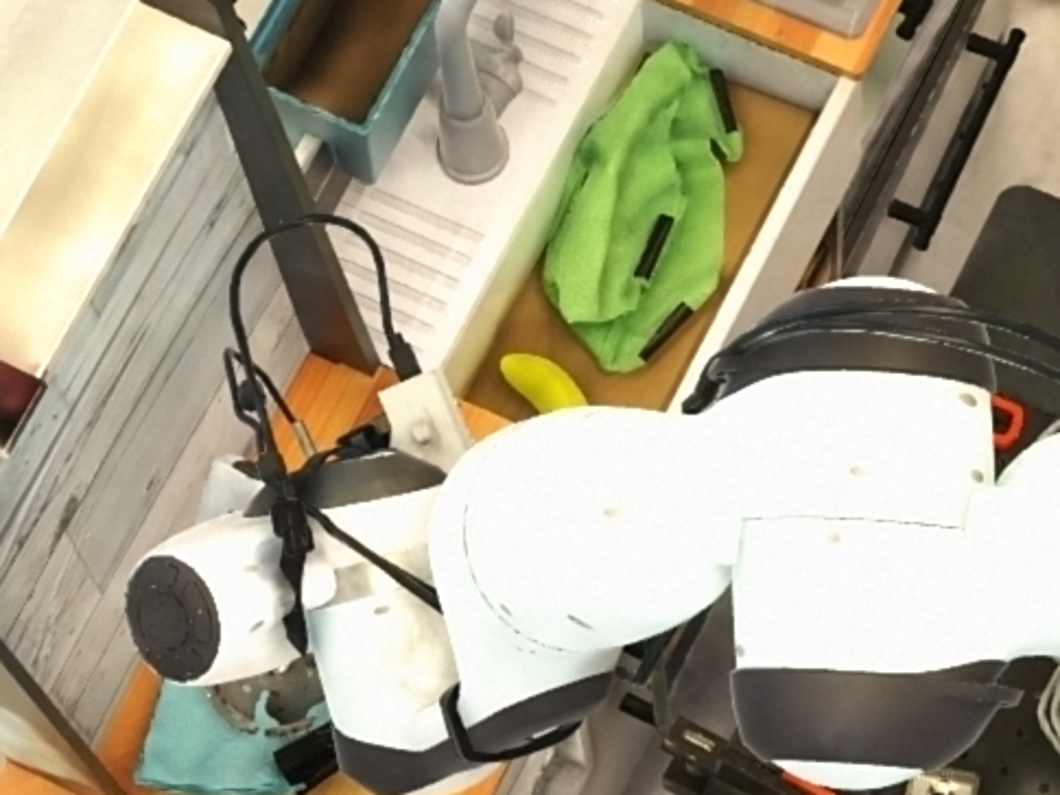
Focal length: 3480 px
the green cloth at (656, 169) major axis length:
24 centimeters
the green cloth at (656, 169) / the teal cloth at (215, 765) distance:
54 centimeters
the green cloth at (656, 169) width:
12 centimeters
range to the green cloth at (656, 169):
242 centimeters
